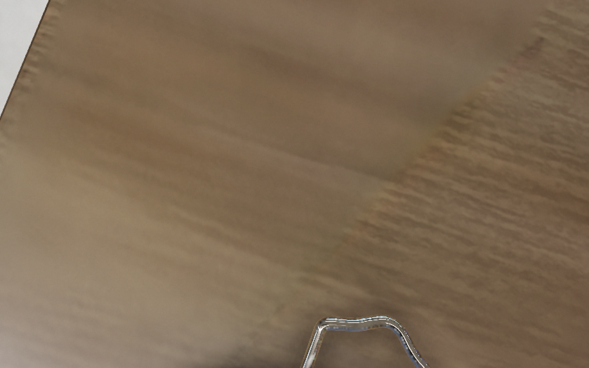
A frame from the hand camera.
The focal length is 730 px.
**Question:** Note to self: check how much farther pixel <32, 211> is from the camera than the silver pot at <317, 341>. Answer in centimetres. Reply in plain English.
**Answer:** 2.7 cm.

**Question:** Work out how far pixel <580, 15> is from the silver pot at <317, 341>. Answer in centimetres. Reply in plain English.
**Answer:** 12.1 cm or so.

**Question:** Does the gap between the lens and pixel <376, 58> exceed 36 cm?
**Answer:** no

